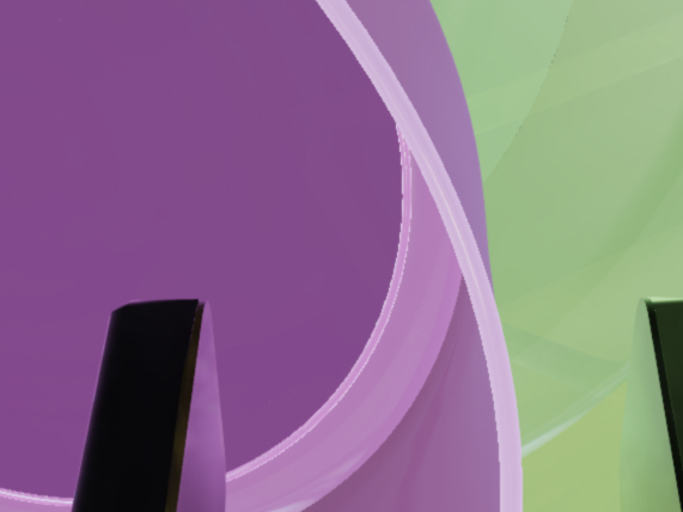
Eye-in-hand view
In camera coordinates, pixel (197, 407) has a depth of 0.107 m.
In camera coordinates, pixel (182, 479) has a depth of 0.099 m.
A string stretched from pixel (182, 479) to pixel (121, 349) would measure 0.012 m.
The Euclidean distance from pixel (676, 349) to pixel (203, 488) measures 0.033 m.
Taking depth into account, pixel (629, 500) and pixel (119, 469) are 0.039 m apart.
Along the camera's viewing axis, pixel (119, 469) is 0.099 m out.
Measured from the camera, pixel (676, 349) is 0.105 m away.
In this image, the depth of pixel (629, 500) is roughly 0.117 m.
